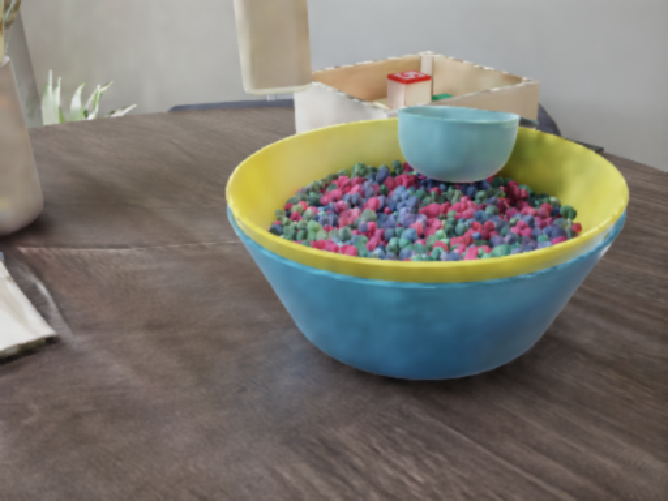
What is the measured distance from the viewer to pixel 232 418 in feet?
0.99

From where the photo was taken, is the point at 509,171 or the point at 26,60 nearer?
the point at 509,171

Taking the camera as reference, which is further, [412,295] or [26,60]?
[26,60]

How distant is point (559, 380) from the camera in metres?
0.32

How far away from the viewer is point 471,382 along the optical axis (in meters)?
0.32

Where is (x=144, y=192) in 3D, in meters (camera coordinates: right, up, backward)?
(-0.136, 0.042, -0.529)

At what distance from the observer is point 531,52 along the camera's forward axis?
5.763 ft

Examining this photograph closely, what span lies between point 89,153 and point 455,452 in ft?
1.45

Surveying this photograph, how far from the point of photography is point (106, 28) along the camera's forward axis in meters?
1.73

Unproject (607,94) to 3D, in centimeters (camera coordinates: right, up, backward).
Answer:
(66.6, 38.0, -180.3)

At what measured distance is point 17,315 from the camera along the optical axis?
0.37 metres

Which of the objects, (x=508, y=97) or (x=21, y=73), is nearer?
(x=508, y=97)

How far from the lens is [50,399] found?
1.040ft

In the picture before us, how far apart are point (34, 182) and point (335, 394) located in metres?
0.28

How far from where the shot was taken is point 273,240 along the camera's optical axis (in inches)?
10.95

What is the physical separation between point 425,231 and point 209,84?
5.056 ft

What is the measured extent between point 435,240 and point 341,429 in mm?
95

